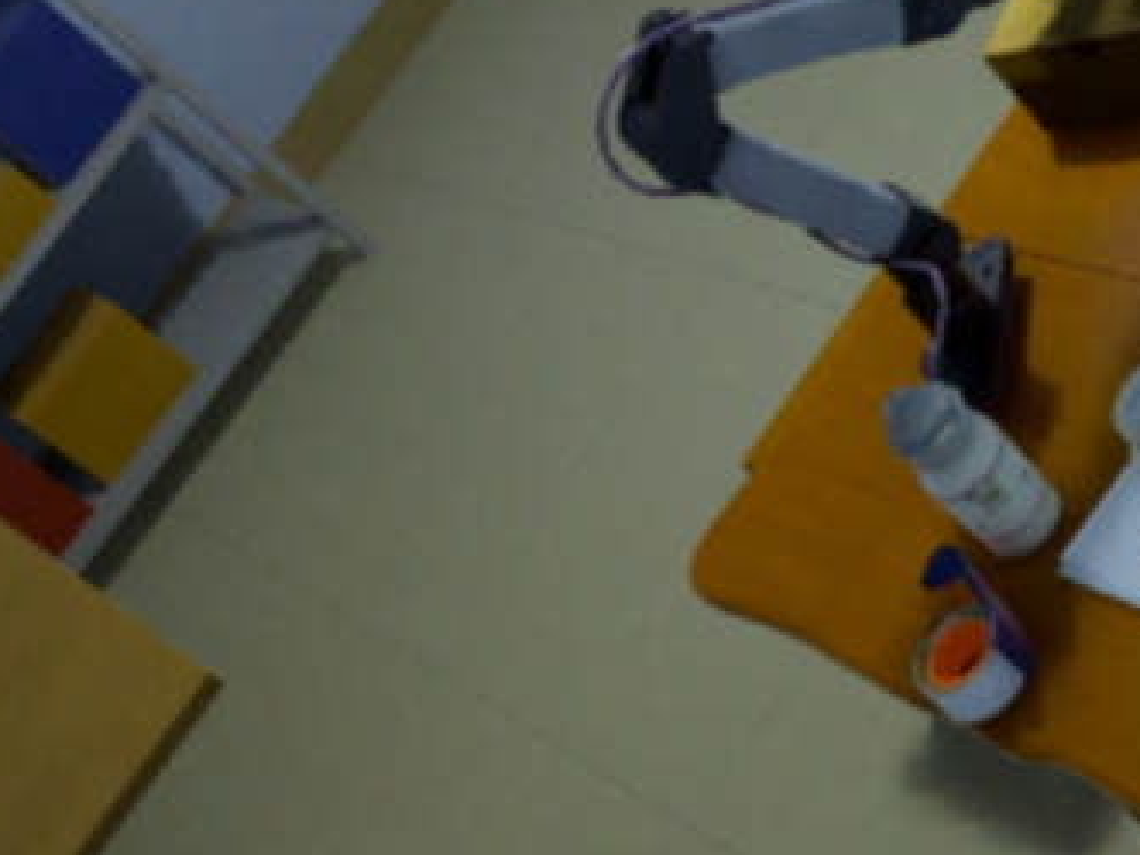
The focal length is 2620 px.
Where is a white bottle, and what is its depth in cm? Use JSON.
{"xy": [1007, 482], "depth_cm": 221.4}
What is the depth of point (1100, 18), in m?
2.419
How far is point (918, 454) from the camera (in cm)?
217.4
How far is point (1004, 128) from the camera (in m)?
2.632
